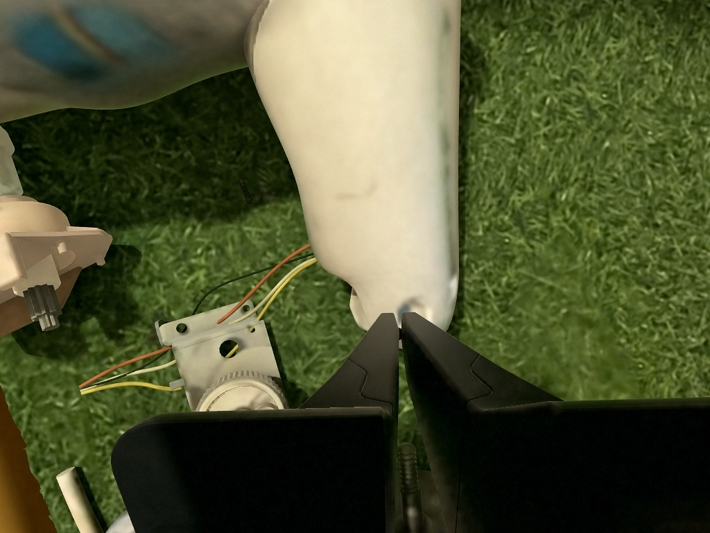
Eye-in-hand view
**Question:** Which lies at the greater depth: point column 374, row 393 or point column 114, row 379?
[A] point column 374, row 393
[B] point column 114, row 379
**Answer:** B

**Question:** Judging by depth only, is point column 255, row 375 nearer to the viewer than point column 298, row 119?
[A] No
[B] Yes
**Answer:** A

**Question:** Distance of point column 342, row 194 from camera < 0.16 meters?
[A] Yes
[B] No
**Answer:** A

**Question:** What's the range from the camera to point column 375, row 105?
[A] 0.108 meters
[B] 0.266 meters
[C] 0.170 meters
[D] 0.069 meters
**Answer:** A

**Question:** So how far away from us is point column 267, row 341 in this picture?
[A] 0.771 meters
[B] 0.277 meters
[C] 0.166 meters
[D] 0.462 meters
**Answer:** C

